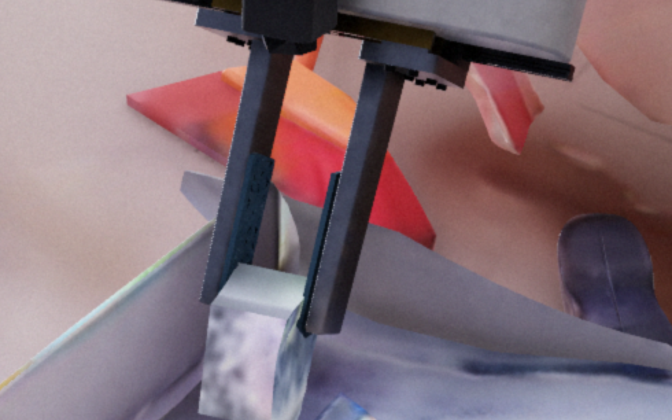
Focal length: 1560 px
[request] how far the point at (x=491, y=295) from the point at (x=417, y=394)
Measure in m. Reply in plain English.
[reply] It comes to 0.045m.
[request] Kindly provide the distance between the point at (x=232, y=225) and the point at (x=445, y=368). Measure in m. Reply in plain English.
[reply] Roughly 0.107m in a straight line.
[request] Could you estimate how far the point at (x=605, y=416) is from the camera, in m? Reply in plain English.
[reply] Looks like 0.531m.
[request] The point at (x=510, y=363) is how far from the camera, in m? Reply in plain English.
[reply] The depth is 0.576m.
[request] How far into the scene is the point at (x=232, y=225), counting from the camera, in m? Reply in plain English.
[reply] Close to 0.529m.
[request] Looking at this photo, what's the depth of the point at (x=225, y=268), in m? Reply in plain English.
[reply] It's 0.529m away.
